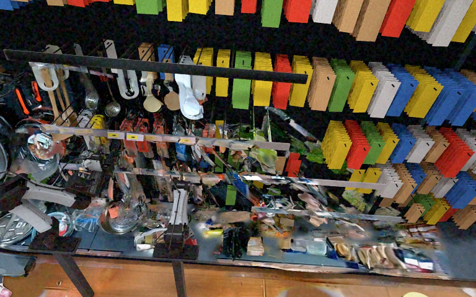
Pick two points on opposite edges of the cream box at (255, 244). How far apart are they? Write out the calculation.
Actual span ≈ 11.1 cm
Edge pixels: (255, 237), (255, 255)
Span in the image = 255 − 237 = 18 px
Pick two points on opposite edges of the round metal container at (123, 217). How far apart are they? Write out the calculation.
Actual span ≈ 27.2 cm
Edge pixels: (99, 219), (143, 217)
Span in the image = √((143 − 99)² + (219 − 217)²) = 44 px
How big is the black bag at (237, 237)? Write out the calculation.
Actual span ≈ 16.4 cm
Edge pixels: (237, 254), (238, 227)
Span in the image = √((238 − 237)² + (254 − 227)²) = 27 px
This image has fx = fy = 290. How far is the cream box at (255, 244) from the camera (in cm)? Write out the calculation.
Distance = focal length × actual span / span in the image = 290 × 11.1 / 18 = 178.8 cm
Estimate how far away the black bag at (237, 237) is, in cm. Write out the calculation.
Distance = focal length × actual span / span in the image = 290 × 16.4 / 27 = 176.1 cm
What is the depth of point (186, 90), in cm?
122.4
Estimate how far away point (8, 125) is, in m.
1.505
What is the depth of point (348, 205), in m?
2.063
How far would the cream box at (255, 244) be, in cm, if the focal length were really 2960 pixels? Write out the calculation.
Distance = focal length × actual span / span in the image = 2960 × 11.1 / 18 = 1825.3 cm
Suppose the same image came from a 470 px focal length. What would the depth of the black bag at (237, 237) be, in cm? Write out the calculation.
Distance = focal length × actual span / span in the image = 470 × 16.4 / 27 = 285.5 cm
